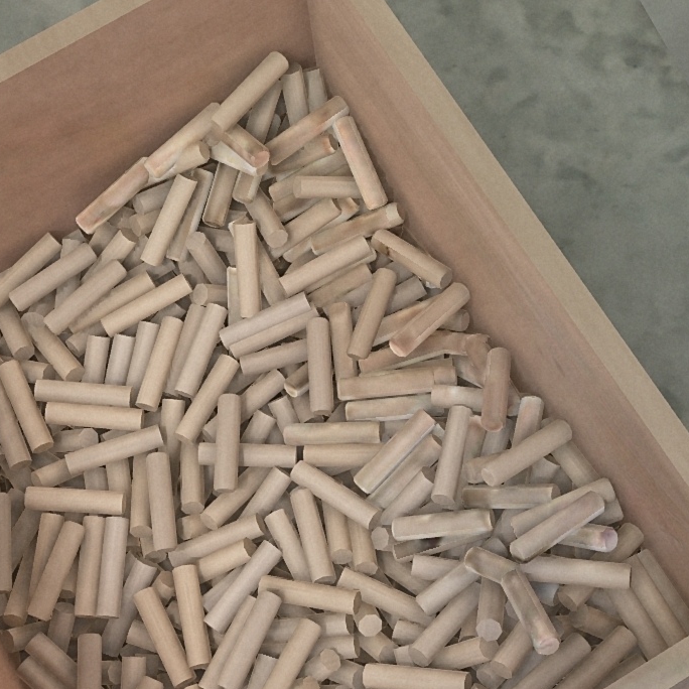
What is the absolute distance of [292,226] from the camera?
683 millimetres

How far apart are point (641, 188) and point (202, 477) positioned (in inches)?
11.23

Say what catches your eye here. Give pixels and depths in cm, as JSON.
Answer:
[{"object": "wooden dowel", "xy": [265, 209], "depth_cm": 68.2}]

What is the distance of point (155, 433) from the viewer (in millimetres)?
663

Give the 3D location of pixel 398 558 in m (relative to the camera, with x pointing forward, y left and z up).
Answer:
(0.637, -0.022, -0.086)

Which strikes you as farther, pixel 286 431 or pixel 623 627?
pixel 286 431

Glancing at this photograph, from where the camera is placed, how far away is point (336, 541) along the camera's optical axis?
25.15 inches

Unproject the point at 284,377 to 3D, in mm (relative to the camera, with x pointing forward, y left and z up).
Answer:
(683, 26, -14)

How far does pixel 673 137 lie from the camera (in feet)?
2.67

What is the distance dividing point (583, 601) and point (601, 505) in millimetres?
37

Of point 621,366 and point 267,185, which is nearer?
point 621,366

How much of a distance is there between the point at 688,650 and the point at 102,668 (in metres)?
0.25

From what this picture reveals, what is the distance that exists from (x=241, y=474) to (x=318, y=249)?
103mm

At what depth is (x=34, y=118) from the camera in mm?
609

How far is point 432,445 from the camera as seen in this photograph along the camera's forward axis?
63.8 cm

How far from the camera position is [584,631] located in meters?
0.59

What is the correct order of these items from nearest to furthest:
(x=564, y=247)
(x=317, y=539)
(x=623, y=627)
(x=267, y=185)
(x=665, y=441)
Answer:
1. (x=665, y=441)
2. (x=623, y=627)
3. (x=317, y=539)
4. (x=267, y=185)
5. (x=564, y=247)

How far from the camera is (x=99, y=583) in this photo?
25.45 inches
